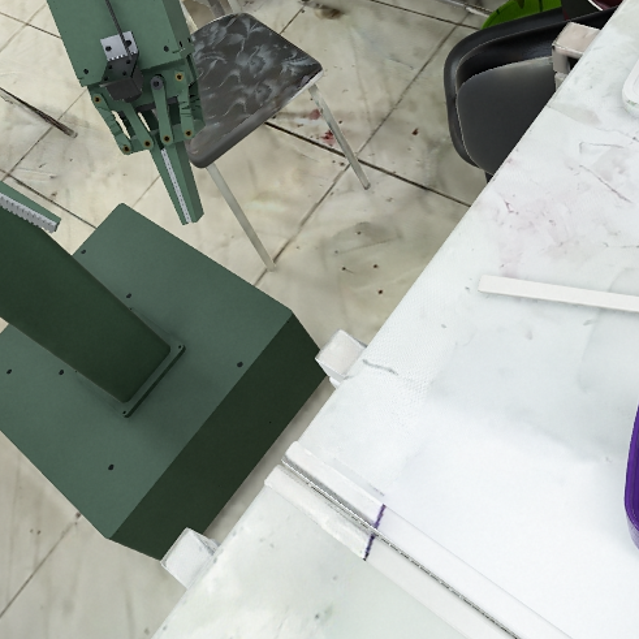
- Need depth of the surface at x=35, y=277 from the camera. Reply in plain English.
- The camera is separated from the surface at x=35, y=277 by 1.25 m.
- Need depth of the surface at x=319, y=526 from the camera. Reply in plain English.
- The camera is separated from the surface at x=319, y=526 by 0.72 m.
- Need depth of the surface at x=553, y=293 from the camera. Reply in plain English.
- The camera is separated from the surface at x=553, y=293 by 0.75 m.
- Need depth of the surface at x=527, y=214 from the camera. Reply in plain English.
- The camera is separated from the surface at x=527, y=214 by 0.80 m.
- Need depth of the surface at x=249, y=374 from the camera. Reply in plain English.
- The camera is separated from the surface at x=249, y=374 by 1.53 m.
